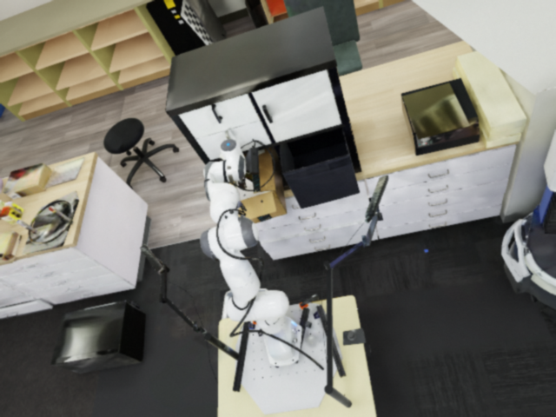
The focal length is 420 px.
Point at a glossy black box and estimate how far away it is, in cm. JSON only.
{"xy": [122, 325], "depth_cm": 291.7}
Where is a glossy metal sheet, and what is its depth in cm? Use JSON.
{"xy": [446, 117], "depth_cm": 207.9}
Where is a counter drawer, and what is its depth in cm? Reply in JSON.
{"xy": [479, 163], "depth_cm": 221.9}
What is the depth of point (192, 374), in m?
2.86
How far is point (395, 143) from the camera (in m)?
2.31
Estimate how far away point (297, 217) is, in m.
2.57
